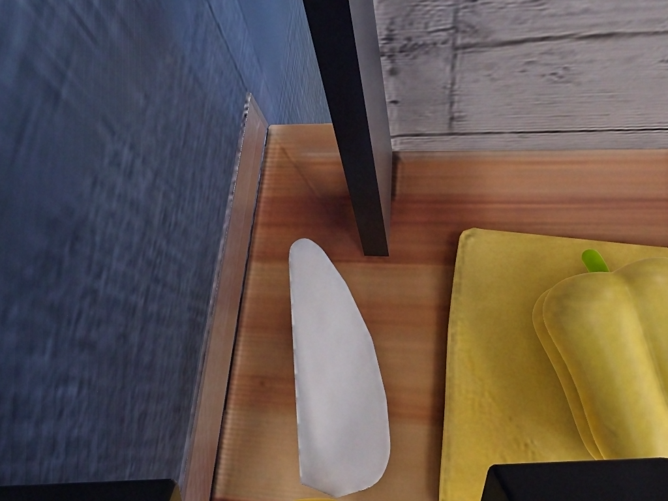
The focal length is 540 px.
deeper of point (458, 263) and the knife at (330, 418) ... Point (458, 263)
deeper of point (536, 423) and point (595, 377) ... Point (536, 423)
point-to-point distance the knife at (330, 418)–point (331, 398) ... 0.5 cm
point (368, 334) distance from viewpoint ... 16.0 cm
